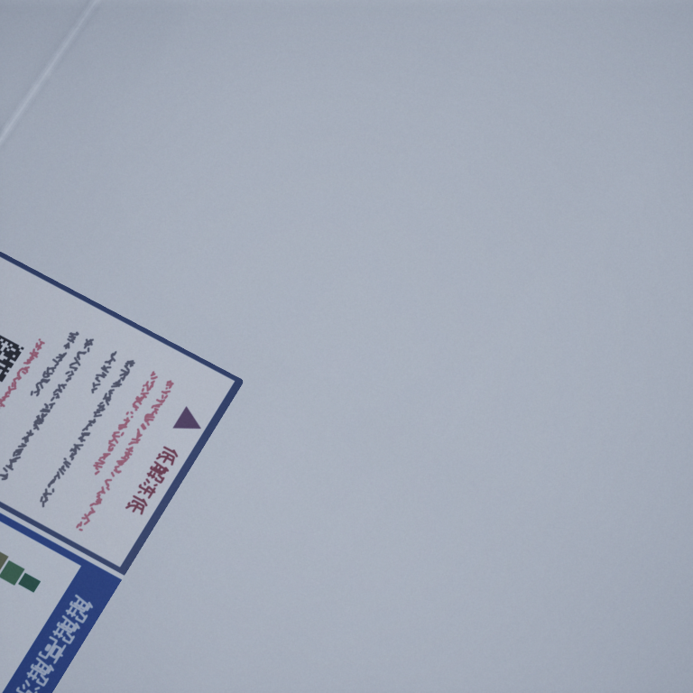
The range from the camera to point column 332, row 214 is 20.6 inches.
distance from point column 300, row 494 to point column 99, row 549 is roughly 1.5 inches
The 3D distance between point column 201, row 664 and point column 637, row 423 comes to 3.7 inches.
